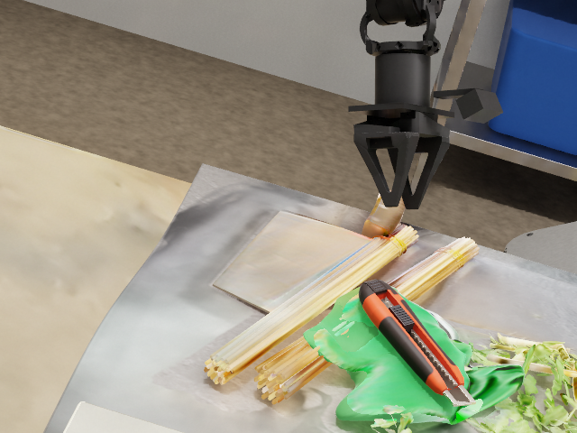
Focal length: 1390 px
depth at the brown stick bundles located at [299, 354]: 1.20 meters
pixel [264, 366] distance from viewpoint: 1.17 meters
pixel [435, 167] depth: 1.43 meters
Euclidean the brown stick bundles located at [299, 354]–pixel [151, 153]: 1.82 meters
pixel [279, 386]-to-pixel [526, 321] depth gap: 0.24 meters
